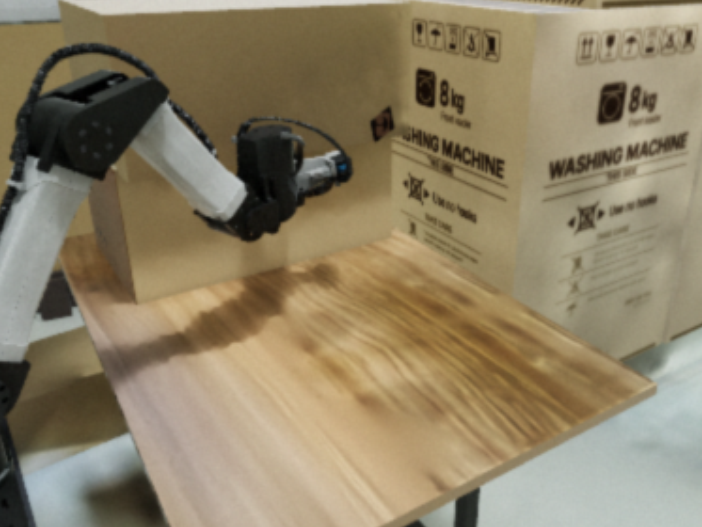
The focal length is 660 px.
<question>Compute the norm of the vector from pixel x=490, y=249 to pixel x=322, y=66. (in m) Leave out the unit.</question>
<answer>0.72</answer>
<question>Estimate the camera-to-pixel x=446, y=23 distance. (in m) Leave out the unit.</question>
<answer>1.51</answer>
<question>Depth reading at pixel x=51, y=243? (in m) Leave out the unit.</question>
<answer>0.67</answer>
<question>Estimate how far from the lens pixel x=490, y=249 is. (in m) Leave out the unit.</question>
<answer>1.57</answer>
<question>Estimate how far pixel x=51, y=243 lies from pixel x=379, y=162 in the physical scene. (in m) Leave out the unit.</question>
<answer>0.66</answer>
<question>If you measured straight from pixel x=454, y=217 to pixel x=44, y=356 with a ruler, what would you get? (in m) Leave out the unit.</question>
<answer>1.20</answer>
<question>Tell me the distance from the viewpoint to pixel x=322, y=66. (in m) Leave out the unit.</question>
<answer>1.02</answer>
